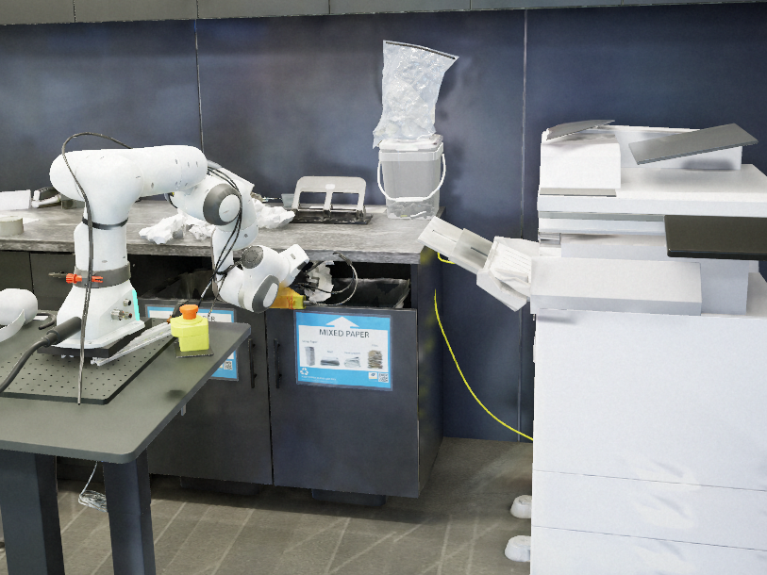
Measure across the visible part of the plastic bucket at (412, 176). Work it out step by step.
Actual span ≈ 23.1 cm
Edge pixels: (411, 150), (411, 219)
Span in the image = 219 − 150 = 69 px
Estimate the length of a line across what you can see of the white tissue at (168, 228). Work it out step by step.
Actual span ≈ 13.9 cm
Edge pixels: (141, 237), (185, 224)
Span in the image = √((185 − 141)² + (237 − 224)²) = 46 px
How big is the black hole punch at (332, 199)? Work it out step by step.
Actual span ≈ 23.4 cm
Edge pixels: (293, 199), (363, 200)
Span in the image = √((363 − 293)² + (200 − 199)²) = 70 px
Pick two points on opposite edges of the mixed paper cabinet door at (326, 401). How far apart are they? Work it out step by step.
Actual span ≈ 45.6 cm
Edge pixels: (269, 402), (417, 400)
Span in the image = √((417 − 269)² + (402 − 400)²) = 148 px
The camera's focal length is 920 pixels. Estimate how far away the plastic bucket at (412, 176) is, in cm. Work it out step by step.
Distance from the camera = focal length × actual span ÷ span in the image = 920 × 23.1 ÷ 69 = 308.0 cm
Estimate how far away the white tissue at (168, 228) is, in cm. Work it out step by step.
Distance from the camera = focal length × actual span ÷ span in the image = 920 × 13.9 ÷ 46 = 278.0 cm
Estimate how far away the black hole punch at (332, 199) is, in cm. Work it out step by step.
Distance from the camera = focal length × actual span ÷ span in the image = 920 × 23.4 ÷ 70 = 307.5 cm
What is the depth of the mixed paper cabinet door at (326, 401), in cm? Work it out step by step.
Distance from the camera = focal length × actual span ÷ span in the image = 920 × 45.6 ÷ 148 = 283.5 cm
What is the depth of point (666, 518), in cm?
230.9
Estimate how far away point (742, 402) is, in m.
2.20
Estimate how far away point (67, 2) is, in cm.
299.7
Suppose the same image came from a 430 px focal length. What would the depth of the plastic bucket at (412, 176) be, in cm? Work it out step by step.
Distance from the camera = focal length × actual span ÷ span in the image = 430 × 23.1 ÷ 69 = 144.0 cm
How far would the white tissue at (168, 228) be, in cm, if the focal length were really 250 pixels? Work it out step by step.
Distance from the camera = focal length × actual span ÷ span in the image = 250 × 13.9 ÷ 46 = 75.5 cm
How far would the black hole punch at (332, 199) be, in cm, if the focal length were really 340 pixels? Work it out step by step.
Distance from the camera = focal length × actual span ÷ span in the image = 340 × 23.4 ÷ 70 = 113.7 cm
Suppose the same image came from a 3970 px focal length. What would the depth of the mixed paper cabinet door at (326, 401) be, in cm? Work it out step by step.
Distance from the camera = focal length × actual span ÷ span in the image = 3970 × 45.6 ÷ 148 = 1223.2 cm
